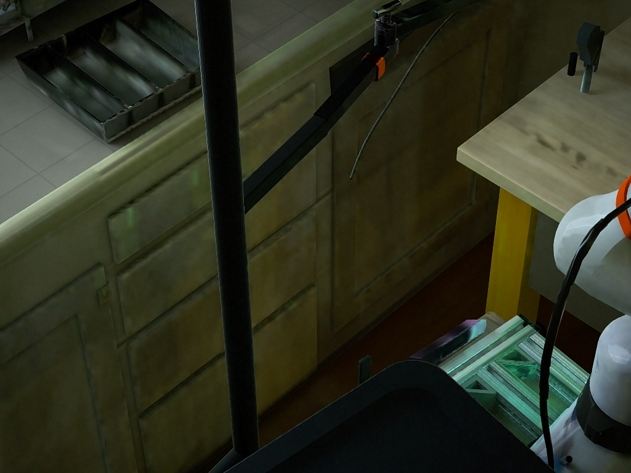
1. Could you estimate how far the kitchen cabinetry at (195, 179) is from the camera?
That's 221 cm.
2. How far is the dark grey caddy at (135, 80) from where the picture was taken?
I'd estimate 213 cm.
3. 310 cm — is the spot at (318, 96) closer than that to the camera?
Yep
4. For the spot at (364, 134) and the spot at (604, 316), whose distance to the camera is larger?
The spot at (364, 134) sits farther back.
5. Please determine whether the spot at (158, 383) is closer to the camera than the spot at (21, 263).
Nope
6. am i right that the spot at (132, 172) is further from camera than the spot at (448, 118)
Nope
